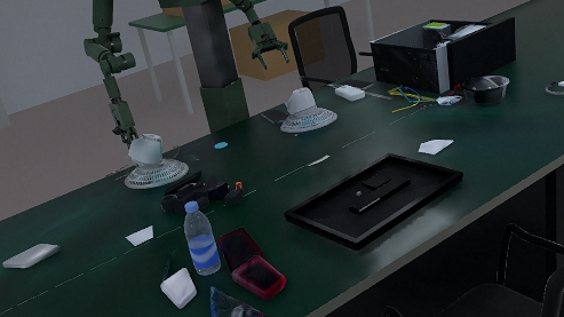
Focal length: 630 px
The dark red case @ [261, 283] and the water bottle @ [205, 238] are 0.19 meters apart.
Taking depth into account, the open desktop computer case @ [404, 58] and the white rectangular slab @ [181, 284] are 1.46 meters apart.
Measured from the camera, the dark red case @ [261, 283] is 1.51 meters away.
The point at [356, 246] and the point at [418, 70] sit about 1.21 meters from each other.
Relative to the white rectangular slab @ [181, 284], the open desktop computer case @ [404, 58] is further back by 1.02 meters.
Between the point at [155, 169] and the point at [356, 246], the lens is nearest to the point at [356, 246].
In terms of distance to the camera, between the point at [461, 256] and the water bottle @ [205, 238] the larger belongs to the point at [461, 256].
